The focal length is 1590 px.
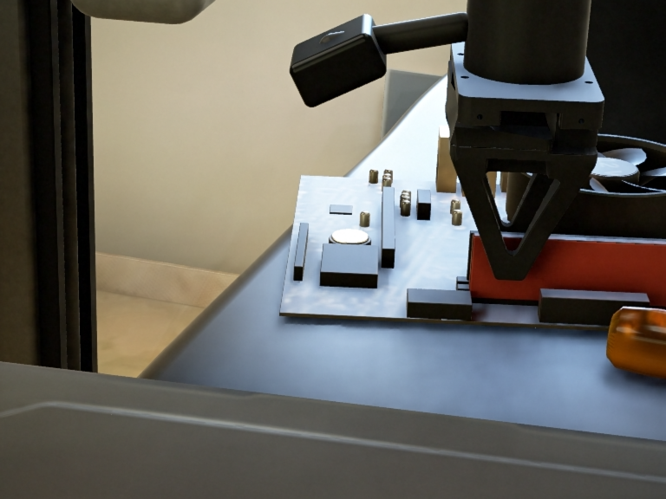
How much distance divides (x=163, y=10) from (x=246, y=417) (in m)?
0.415

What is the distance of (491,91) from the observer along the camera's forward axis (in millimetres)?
712

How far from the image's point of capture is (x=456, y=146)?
2.381 feet

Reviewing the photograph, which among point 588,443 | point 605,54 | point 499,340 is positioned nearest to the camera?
point 588,443

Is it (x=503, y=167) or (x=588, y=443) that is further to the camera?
(x=503, y=167)

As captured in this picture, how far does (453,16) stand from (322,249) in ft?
0.559

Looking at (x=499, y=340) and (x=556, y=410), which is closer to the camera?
(x=556, y=410)

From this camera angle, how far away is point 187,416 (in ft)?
2.196

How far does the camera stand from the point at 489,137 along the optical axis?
723 mm

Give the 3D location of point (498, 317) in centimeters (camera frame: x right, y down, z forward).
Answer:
(8.1, 3.3, 77.8)

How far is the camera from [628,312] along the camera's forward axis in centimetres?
72.7

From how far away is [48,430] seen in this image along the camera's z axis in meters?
0.653

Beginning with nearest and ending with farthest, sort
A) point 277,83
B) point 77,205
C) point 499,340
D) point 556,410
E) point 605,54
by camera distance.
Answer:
point 556,410, point 499,340, point 605,54, point 77,205, point 277,83

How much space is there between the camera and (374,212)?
91.1cm

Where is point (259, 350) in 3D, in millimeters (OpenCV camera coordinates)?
(-34, 47, 745)

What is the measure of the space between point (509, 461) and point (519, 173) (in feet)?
0.742

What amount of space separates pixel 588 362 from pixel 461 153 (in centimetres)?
11.6

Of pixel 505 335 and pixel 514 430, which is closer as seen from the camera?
pixel 514 430

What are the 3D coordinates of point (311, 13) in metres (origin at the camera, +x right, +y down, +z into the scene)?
(-0.036, -0.398, 2.674)

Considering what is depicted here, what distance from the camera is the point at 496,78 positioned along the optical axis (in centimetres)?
72.7

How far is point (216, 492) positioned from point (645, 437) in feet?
0.628

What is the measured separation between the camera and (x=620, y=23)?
0.964 m

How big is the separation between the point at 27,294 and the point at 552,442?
579mm
